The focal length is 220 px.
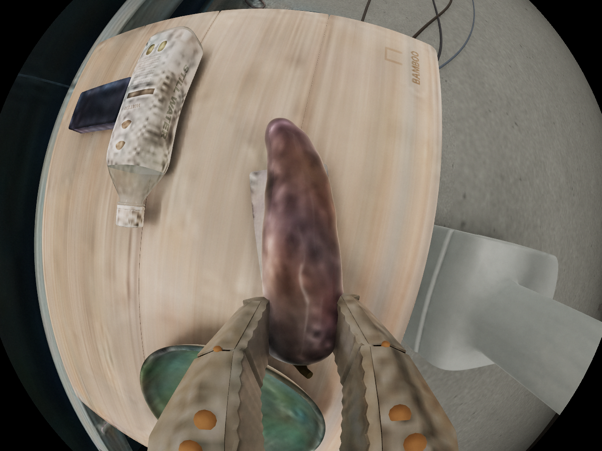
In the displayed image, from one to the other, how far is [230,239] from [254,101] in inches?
5.41

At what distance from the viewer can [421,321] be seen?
499 mm

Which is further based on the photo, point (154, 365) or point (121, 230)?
point (121, 230)

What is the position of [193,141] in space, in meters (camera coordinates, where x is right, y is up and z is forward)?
(-0.109, 0.085, 0.194)

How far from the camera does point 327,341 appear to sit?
3.65 inches

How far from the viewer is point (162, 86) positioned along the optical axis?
0.14 metres

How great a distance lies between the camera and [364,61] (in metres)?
0.19

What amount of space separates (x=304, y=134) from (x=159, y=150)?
0.14 metres

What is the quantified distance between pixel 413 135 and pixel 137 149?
0.26 m

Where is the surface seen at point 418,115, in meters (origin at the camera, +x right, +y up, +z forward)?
(0.123, 0.116, 0.190)

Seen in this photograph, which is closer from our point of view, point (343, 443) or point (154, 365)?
point (343, 443)

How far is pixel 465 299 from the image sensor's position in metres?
0.38

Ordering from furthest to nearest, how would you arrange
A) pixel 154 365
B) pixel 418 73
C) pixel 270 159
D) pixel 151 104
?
1. pixel 418 73
2. pixel 154 365
3. pixel 151 104
4. pixel 270 159

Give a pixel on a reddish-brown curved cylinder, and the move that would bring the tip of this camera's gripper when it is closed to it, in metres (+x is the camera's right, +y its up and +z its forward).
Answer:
[298, 338], offset (-0.001, -0.006, -0.027)

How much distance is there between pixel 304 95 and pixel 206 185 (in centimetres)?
12.9

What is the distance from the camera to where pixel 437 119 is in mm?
189

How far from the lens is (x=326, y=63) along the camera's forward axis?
19.0 cm

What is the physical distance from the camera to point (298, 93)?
0.628ft
